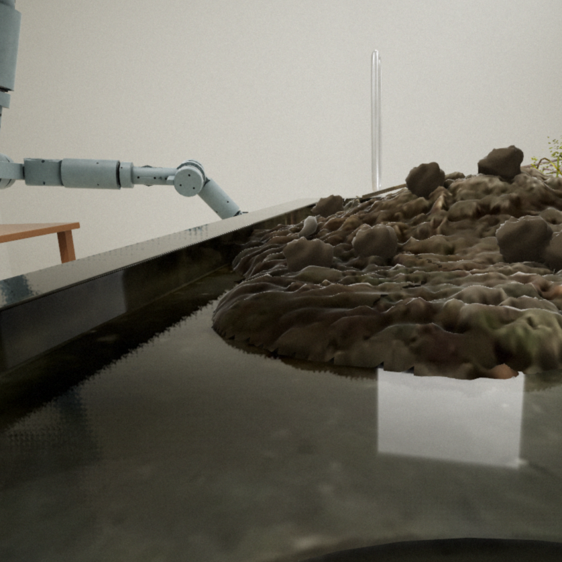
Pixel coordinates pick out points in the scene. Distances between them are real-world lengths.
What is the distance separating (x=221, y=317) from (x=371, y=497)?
0.379 ft

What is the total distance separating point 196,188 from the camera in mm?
911

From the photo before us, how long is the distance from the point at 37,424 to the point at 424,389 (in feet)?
0.332

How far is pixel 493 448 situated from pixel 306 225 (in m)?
0.217

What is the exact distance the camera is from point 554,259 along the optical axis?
0.213m

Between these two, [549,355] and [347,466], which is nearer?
[347,466]

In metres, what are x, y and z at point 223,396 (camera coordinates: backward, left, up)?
(-0.139, 0.016, -0.032)

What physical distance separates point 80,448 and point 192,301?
0.134 meters

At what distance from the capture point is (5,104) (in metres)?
0.841

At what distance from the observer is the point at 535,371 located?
0.145 metres

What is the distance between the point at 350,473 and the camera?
0.101 meters

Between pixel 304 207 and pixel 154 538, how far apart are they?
0.471 meters

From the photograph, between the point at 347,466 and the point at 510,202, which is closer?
the point at 347,466

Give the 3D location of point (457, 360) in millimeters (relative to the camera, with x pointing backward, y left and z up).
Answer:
(-147, -50, -23)

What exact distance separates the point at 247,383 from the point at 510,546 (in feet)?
0.266

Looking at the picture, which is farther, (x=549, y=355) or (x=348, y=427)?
(x=549, y=355)

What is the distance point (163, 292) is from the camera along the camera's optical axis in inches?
10.44

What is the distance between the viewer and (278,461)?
106 millimetres

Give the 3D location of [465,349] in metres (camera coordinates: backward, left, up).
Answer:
(-0.148, -0.053, -0.020)

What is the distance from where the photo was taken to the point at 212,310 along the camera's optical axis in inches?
8.99

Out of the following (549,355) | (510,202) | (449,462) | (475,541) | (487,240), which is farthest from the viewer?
(510,202)

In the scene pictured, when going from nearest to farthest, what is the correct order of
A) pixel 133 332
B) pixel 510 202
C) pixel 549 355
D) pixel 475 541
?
pixel 475 541
pixel 549 355
pixel 133 332
pixel 510 202

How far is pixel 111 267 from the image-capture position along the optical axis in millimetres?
230
